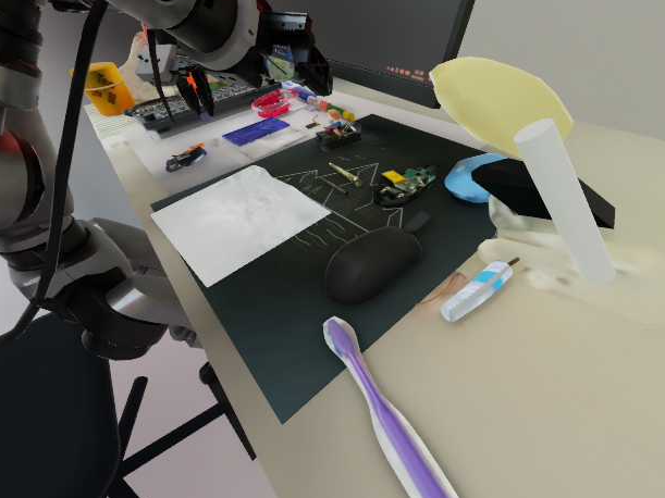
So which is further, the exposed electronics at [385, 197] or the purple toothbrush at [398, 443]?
The exposed electronics is farther.
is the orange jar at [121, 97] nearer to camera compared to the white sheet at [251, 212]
no
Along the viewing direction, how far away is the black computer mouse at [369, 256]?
It's roughly 275 mm from the lens.
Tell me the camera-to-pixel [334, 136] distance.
It's roughly 539 mm from the lens.
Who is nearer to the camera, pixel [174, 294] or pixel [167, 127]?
Closer: pixel [174, 294]
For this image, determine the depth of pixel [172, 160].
563 mm or so.
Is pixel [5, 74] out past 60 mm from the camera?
yes
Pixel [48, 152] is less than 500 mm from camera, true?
yes
